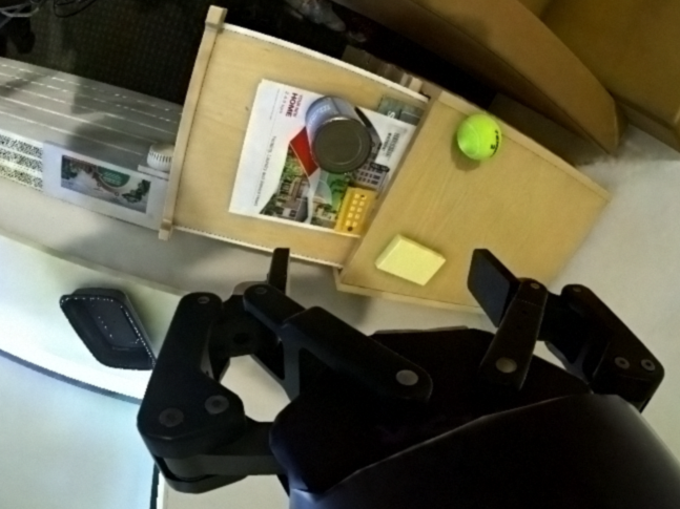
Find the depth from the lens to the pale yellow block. 593 millimetres
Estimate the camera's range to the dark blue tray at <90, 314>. 555 millimetres
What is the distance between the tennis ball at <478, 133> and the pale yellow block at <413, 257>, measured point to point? 249 millimetres
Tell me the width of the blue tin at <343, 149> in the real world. 68 millimetres
